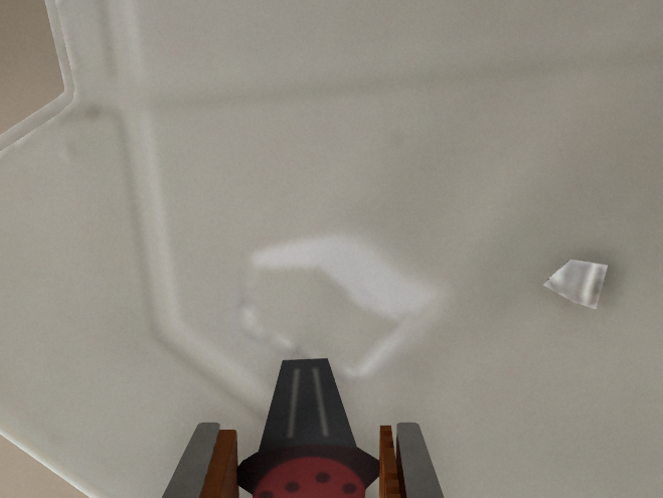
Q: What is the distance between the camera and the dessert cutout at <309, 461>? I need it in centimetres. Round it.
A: About 15cm
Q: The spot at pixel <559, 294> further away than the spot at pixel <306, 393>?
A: Yes
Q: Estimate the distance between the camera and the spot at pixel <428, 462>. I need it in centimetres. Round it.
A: About 14cm
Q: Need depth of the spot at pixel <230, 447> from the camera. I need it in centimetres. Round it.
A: About 14cm
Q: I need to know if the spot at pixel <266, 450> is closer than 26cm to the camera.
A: Yes
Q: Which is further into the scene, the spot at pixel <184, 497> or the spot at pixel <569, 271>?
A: The spot at pixel <569, 271>
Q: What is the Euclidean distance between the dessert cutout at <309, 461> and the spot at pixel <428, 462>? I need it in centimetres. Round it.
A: About 2cm
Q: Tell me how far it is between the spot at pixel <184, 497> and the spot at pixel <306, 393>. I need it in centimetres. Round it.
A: About 3cm
